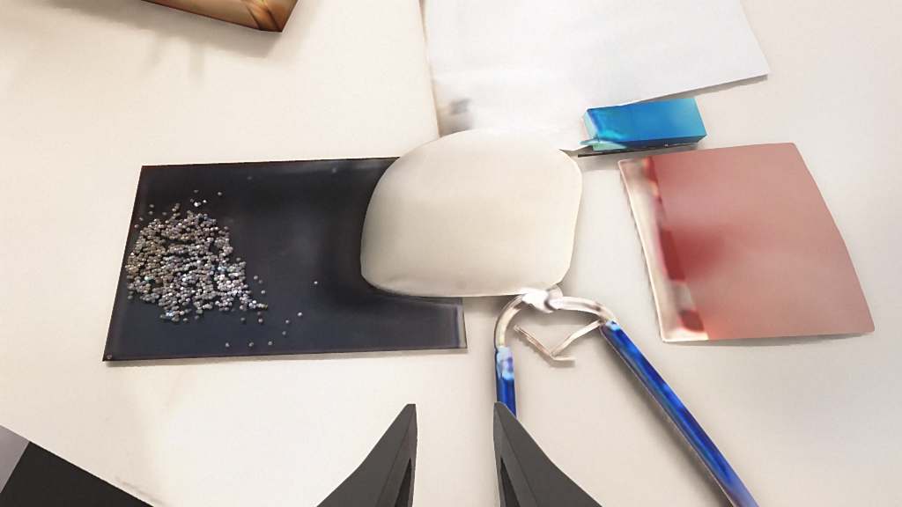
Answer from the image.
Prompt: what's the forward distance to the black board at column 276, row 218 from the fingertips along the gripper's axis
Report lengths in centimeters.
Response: The black board at column 276, row 218: 8.4 cm.

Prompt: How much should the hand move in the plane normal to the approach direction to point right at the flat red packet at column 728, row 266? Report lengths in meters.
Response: It's 0.137 m to the right and 0.031 m up.

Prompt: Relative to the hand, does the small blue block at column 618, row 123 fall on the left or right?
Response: Right, that's it.

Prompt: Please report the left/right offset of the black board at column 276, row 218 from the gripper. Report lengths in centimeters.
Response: Maybe 9.7 cm to the left.

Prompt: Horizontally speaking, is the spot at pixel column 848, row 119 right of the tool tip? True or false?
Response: true

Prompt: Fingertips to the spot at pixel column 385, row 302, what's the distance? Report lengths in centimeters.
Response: I estimate 7.0 cm.

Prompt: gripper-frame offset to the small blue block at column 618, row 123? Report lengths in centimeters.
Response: In the tool frame, the offset from the fingertips to the small blue block at column 618, row 123 is 9.3 cm to the right, 10.2 cm up and 10.4 cm forward.

